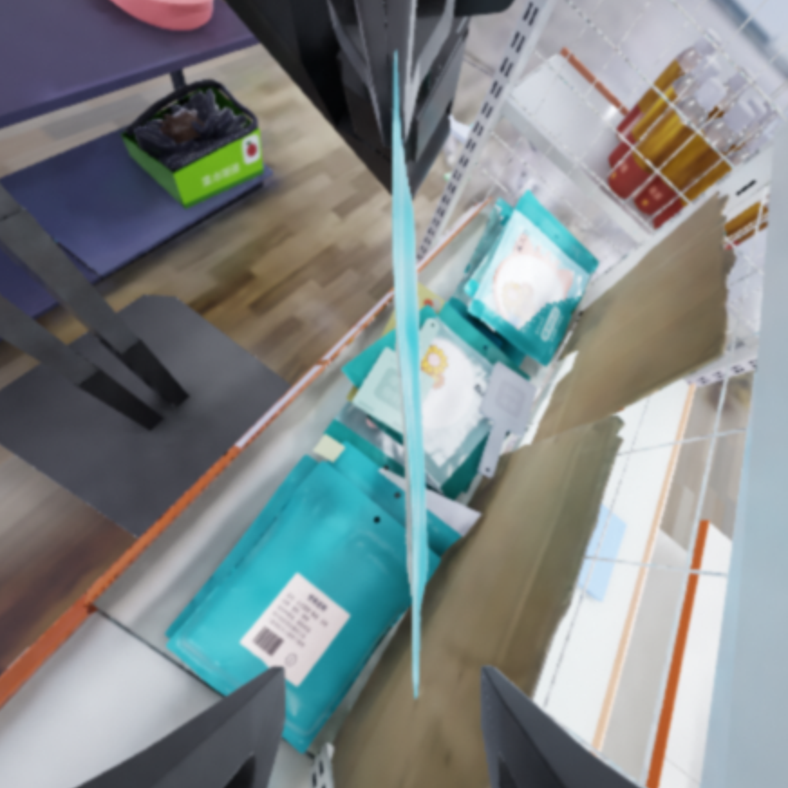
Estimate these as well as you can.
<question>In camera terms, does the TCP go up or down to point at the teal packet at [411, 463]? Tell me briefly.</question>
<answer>The gripper should go up.</answer>
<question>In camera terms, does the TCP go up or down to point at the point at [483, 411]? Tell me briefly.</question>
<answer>The gripper should go up.</answer>
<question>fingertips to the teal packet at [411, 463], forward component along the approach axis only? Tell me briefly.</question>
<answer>Looks like 21mm.</answer>
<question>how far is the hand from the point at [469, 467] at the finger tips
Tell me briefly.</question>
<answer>Distance is 386mm.</answer>
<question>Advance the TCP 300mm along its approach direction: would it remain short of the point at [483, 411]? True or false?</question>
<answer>true</answer>
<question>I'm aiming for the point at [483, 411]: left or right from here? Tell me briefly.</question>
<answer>The point at [483, 411]? right.</answer>
